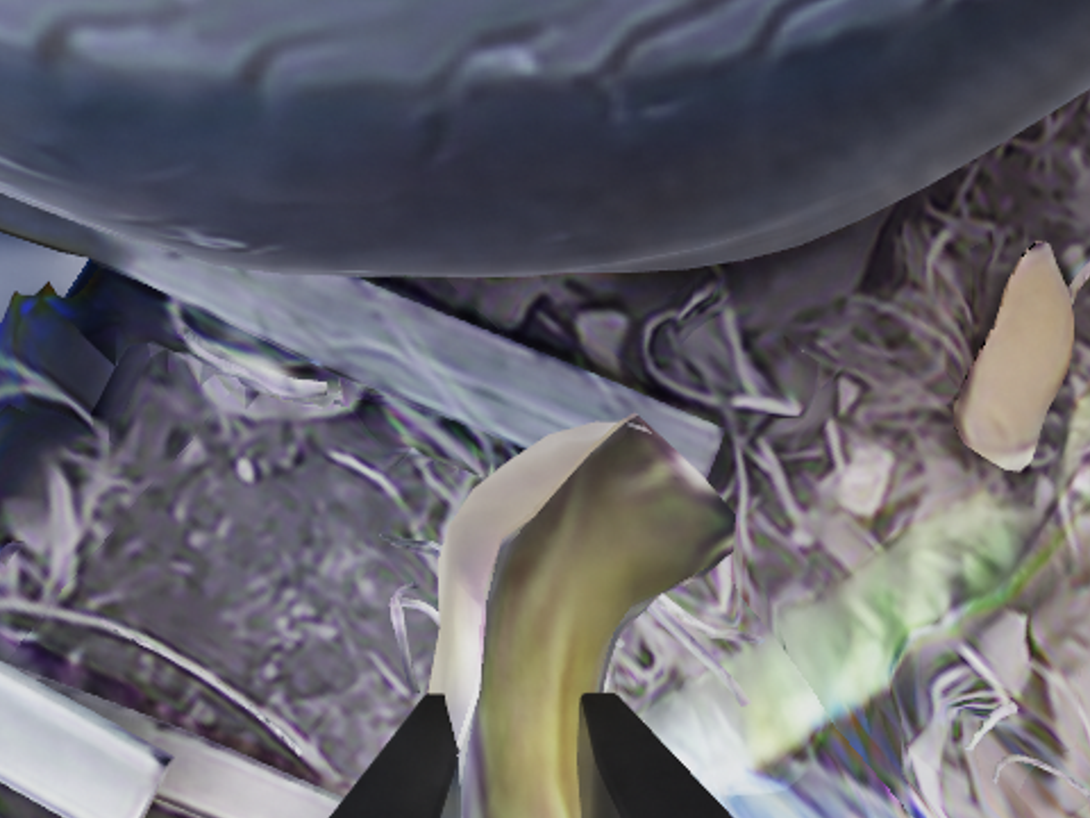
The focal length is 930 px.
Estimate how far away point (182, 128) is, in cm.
15.2
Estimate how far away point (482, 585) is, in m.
0.093
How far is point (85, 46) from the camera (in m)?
0.142
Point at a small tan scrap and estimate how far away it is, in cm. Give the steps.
Position in the image: (1043, 330)
Edge pixels: (982, 456), (1058, 270)
Apparent span = sqrt((1058 - 982)**2 + (456 - 270)**2) = 201 px
Actual span ~ 7.1 cm
Depth = focal length * actual span / apparent span = 930 * 7.1 / 201 = 32.9 cm
